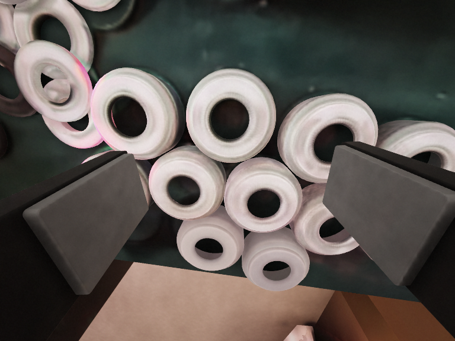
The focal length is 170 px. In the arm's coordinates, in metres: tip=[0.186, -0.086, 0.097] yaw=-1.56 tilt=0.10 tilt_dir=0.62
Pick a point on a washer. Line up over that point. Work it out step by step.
Washer: pixel (51, 53)
Where the gripper would land: (236, 149)
Error right in the picture ~ -0.138 m
Error up in the picture ~ 0.073 m
Picture right, in the arm's axes = (cos(yaw), sin(yaw)) = (cos(-1.56), sin(-1.56)) = (0.011, -1.000)
Picture up, in the arm's axes = (-sin(yaw), cos(yaw)) = (1.000, 0.011)
Move = error right * picture right + error up * picture up = -0.138 * (0.011, -1.000) + 0.073 * (1.000, 0.011) = (0.071, 0.139) m
New position = tip + move = (0.186, -0.086) + (0.071, 0.139) = (0.257, 0.053) m
Distance to move = sqrt(0.071**2 + 0.139**2) = 0.156 m
Lined up before moving (within 0.02 m)? 0.156 >= 0.02, so no
